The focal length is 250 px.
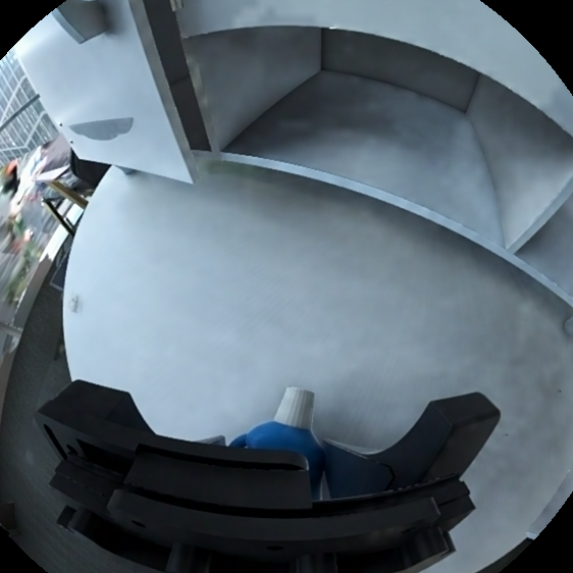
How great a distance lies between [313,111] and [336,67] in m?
0.19

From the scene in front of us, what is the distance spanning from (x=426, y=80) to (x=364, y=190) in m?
0.29

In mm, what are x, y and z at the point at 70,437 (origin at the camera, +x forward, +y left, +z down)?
(29, 43, 30)

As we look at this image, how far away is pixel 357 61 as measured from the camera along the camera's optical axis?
25.4 centimetres

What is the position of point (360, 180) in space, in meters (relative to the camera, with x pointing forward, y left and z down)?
(0.157, -0.052, -0.074)

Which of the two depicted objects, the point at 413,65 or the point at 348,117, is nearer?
the point at 348,117

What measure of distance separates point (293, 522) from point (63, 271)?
1.74 meters

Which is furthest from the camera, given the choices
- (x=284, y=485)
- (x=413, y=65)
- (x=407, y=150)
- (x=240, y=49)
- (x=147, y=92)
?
(x=413, y=65)

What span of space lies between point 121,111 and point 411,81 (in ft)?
1.23

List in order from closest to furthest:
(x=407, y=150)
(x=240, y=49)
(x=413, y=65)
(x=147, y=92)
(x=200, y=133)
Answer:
(x=147, y=92), (x=240, y=49), (x=407, y=150), (x=200, y=133), (x=413, y=65)

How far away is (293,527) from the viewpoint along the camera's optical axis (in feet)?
0.07

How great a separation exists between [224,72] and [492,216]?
0.24m

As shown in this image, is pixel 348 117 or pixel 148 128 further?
pixel 348 117

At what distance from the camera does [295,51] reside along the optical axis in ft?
0.65

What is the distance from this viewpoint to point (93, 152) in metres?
0.20

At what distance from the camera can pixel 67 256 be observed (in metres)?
1.14

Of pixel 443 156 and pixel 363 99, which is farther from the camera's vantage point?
pixel 363 99

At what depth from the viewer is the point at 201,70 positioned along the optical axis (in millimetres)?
114

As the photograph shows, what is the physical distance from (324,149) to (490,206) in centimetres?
14.9

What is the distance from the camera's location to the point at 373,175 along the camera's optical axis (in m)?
0.16

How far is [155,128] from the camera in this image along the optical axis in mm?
134

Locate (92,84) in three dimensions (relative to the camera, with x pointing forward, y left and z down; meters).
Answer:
(0.103, 0.148, -0.162)

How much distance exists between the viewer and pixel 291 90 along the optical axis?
238 millimetres
